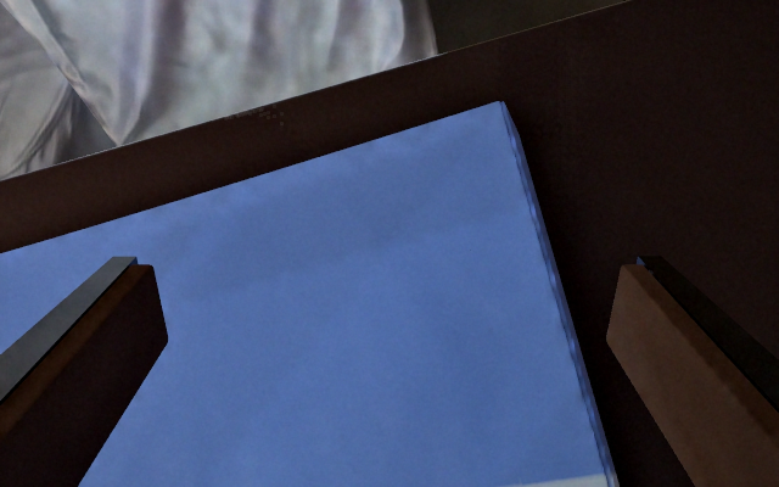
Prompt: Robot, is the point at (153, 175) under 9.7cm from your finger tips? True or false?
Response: false

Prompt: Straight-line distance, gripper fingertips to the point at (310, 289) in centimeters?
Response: Around 6.7cm, I'd say.

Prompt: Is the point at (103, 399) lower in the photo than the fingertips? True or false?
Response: True.

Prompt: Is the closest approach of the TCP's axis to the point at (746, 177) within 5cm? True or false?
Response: false

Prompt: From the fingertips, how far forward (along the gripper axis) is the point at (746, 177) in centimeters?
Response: Looks like 7.1cm.

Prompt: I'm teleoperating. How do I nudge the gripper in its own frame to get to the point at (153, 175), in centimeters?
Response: The gripper should go 9.0cm left, 1.8cm down and 12.1cm forward.

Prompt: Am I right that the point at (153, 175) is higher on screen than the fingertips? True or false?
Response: True.

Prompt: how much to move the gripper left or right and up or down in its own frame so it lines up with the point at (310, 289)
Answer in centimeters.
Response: In the end effector's frame, pointing the fingers straight at the point at (310, 289) calls for a shift of 2.2cm left and 3.0cm down.

